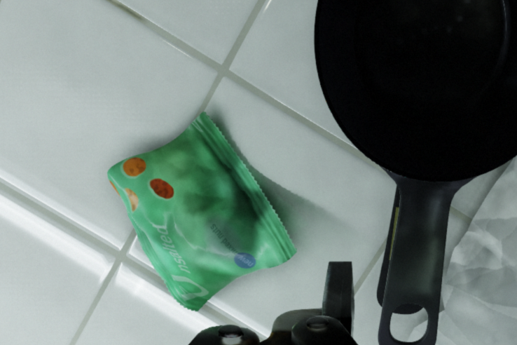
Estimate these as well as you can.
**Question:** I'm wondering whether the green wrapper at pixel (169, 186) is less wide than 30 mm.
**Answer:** no

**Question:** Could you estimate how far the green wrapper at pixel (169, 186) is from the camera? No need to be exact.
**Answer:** 25 cm

